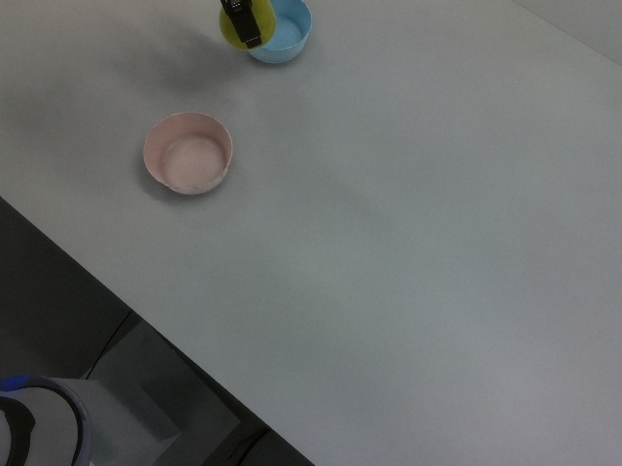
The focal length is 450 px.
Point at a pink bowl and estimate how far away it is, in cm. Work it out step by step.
Position in the image: (190, 165)
Endpoints: (149, 132), (227, 170)
Size in pixels = √((227 − 149)² + (170 − 132)²) = 87 px
Actual size ≈ 12.3 cm
Distance from the camera = focal length × actual size / size in pixels = 450 × 12.3 / 87 = 63.6 cm
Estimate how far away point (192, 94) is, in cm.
69.1
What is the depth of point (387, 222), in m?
0.642
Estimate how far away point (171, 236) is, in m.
0.614
